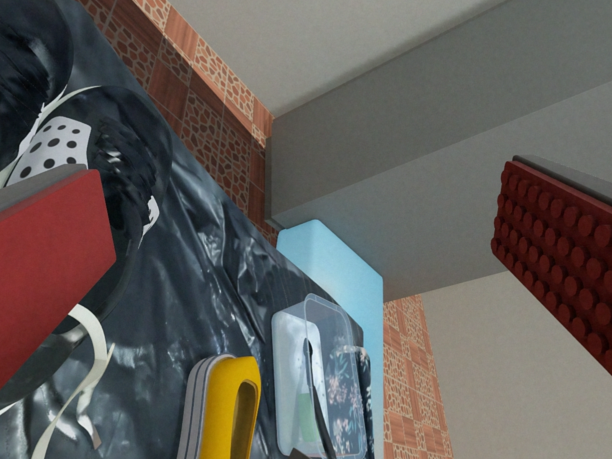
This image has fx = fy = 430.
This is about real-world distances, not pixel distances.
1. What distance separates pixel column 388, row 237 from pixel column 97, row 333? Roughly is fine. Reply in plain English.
The real-world distance between pixel column 388, row 237 and pixel column 97, row 333 is approximately 4 ft.
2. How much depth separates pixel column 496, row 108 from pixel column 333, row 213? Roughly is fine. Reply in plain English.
The range offset of pixel column 333, row 213 beyond pixel column 496, row 108 is 1 ft.
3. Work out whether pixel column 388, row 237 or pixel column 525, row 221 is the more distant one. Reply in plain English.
From the camera's viewpoint, the farther of pixel column 388, row 237 and pixel column 525, row 221 is pixel column 388, row 237.
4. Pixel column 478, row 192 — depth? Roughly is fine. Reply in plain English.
Pixel column 478, row 192 has a depth from the camera of 4 ft.
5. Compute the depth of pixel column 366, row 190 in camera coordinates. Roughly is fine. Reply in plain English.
From the viewpoint of this photo, pixel column 366, row 190 is 4 ft away.
